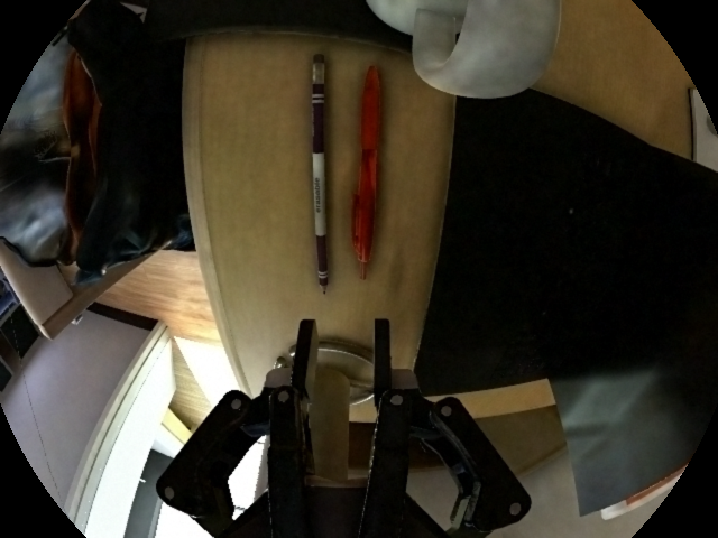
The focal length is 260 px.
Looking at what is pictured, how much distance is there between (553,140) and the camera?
0.462ft

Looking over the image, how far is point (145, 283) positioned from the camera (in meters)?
1.21

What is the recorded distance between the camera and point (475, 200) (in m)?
0.17

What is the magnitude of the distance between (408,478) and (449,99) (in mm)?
1238

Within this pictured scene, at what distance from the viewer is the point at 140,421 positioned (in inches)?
42.80

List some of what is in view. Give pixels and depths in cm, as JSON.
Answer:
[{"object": "red pen", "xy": [361, 238], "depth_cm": 19.1}, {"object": "paper towel holder", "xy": [342, 349], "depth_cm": 25.9}]

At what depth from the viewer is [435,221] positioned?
0.642 ft

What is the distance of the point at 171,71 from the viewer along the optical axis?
0.15 meters

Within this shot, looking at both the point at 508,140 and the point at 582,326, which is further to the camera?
the point at 582,326

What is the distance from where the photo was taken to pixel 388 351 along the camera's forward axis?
4.33 inches

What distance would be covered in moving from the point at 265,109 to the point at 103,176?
11.6cm

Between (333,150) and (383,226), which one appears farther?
(383,226)

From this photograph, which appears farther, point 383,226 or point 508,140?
point 383,226

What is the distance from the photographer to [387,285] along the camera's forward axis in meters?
0.23

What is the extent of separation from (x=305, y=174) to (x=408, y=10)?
12.7 centimetres

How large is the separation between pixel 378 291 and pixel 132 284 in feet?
5.66

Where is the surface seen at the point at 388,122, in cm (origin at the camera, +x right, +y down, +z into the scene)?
(2.0, -9.8, 15.7)

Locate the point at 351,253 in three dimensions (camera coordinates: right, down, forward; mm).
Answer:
(-6, -12, 212)
